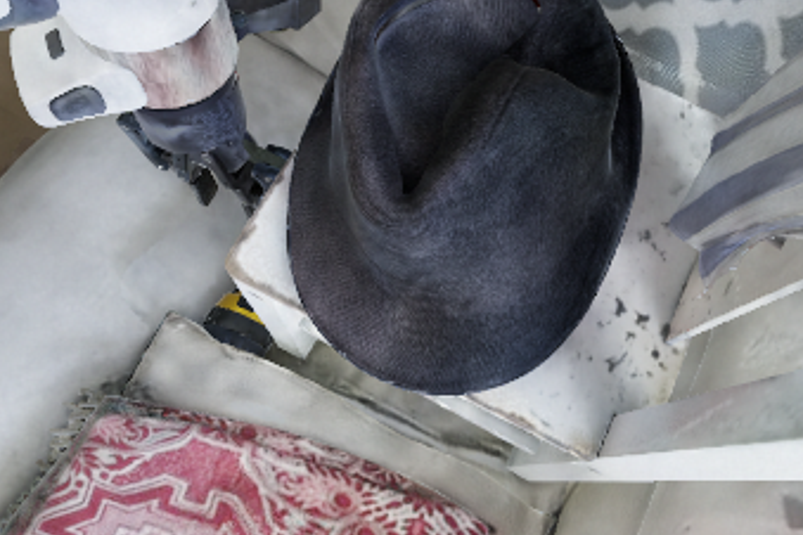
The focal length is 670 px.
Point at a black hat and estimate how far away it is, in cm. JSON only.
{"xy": [425, 226], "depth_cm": 29.5}
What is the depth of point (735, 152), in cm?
31.5
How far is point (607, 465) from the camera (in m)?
0.413
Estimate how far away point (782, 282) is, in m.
0.316
